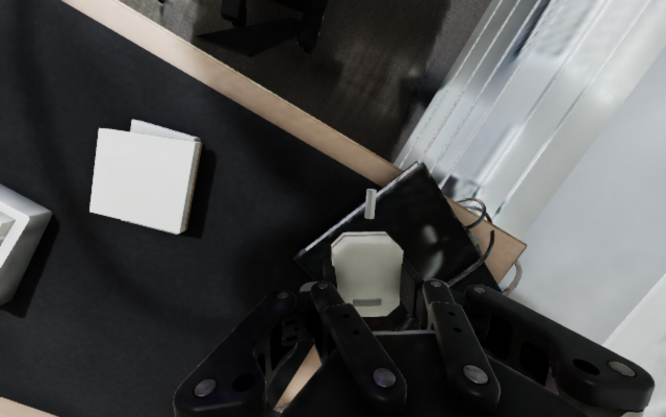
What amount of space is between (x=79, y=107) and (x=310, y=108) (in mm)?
782

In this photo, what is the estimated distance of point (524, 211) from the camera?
412mm

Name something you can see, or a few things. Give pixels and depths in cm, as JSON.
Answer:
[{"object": "white flat box", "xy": [157, 165], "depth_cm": 20.6}]

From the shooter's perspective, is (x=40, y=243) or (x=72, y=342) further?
(x=72, y=342)

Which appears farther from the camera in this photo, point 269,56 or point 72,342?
point 269,56

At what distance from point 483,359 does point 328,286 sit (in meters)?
0.066

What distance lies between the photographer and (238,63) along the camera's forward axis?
2.914ft

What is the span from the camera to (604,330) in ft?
0.902

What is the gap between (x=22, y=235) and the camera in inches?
8.59

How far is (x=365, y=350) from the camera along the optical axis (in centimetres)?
7.6

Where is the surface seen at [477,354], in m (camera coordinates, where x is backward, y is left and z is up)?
(-0.075, -0.043, -0.044)

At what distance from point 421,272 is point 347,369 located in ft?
0.604

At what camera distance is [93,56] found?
207 mm

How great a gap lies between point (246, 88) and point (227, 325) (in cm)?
23.8

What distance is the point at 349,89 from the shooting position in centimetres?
92.3

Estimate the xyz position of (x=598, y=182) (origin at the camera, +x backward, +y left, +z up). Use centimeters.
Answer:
(-35.5, -37.5, 3.6)

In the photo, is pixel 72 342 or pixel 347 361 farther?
pixel 72 342

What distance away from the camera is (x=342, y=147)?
0.775ft
